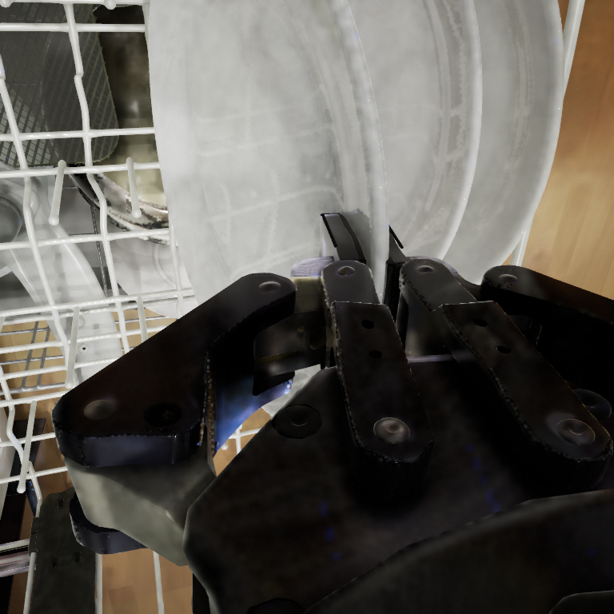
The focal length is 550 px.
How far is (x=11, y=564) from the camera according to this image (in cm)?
42.6

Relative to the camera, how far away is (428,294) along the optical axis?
11.9 centimetres

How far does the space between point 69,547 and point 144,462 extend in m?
0.401

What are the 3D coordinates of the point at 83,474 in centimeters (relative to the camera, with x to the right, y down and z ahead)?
(-3.4, 2.6, 8.4)

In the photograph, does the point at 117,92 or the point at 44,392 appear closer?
the point at 117,92

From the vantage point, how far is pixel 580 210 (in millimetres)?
1231

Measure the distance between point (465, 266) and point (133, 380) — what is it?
0.669 feet

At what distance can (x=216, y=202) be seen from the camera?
26.5 cm

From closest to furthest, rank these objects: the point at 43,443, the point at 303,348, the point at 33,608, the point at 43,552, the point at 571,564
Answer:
the point at 571,564, the point at 303,348, the point at 33,608, the point at 43,552, the point at 43,443

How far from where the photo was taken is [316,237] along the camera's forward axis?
18.6 cm

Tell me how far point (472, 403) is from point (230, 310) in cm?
5.0

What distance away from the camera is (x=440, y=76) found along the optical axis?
21.3 centimetres

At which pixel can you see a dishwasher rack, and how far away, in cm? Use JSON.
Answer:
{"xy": [41, 242], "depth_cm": 32.5}

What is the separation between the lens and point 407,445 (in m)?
0.074

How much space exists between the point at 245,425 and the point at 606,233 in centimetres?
95.9

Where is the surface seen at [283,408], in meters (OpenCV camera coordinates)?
(-0.004, 0.017, 0.092)

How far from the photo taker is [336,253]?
0.142 meters

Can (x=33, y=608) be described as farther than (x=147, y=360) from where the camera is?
Yes
